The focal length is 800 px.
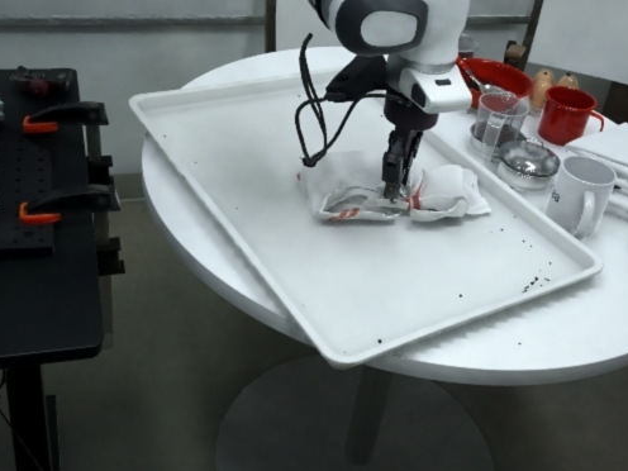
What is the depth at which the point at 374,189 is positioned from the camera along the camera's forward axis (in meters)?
1.14

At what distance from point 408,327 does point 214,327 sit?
1.06 m

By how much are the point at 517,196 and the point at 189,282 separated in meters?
1.10

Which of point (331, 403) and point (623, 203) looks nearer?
point (623, 203)

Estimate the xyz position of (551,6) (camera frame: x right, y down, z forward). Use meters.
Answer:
(0.689, -0.663, 2.284)

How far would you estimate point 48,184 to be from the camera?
970mm

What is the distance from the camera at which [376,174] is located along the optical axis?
1.18 m

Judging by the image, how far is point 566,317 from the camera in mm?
1025

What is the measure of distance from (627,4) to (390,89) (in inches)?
59.90

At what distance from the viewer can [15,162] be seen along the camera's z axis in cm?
99.9

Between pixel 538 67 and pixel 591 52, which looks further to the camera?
pixel 538 67

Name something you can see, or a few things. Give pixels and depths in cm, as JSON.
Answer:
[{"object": "white towel", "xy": [438, 199], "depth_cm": 114.8}, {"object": "chair", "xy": [621, 34], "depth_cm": 227.0}, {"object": "white mug", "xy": [567, 199], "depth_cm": 114.5}, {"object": "red mug", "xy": [557, 127], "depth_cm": 137.8}, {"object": "white tray", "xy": [319, 274], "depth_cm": 102.5}]

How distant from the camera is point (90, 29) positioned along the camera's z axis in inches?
78.55

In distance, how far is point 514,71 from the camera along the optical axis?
1.51 metres

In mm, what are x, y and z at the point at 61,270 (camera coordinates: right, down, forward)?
(-267, 37, 858)

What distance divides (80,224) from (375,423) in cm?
85.8

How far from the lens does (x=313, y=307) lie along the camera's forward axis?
3.194 feet

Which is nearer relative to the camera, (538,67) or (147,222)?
(147,222)
